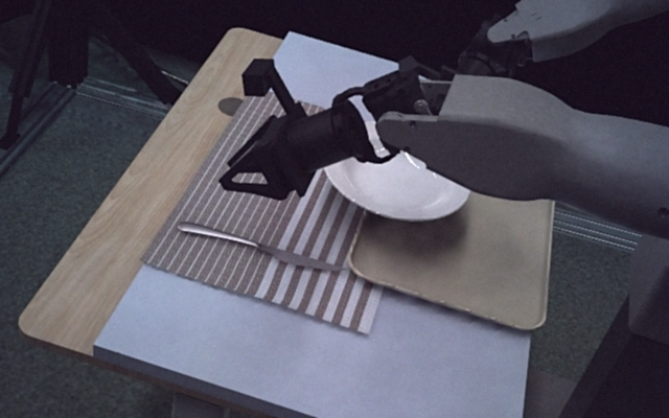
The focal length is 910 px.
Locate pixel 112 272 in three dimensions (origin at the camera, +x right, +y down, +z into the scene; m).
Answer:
(-0.279, 0.079, 1.138)

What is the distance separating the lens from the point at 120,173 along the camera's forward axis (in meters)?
2.310

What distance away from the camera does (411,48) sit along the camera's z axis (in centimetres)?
262.9

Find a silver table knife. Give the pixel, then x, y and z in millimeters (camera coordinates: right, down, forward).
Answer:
(306,260), at (-36, 67, 1176)

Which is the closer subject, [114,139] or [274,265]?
[274,265]

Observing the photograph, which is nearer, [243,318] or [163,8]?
[243,318]

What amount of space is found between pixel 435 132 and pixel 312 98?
0.632 metres

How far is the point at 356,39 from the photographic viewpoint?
262.0cm

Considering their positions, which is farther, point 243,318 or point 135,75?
point 135,75

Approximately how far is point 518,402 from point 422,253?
0.835 ft

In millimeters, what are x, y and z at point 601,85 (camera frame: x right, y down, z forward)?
(758, -351, 2569)

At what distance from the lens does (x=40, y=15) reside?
2.255 m

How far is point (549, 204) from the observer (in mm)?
1373

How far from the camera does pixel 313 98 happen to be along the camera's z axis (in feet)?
4.858

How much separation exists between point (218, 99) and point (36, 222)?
0.857 meters

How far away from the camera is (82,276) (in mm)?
1123

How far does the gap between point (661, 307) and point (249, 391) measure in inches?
21.24

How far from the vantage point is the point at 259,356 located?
1.050 metres
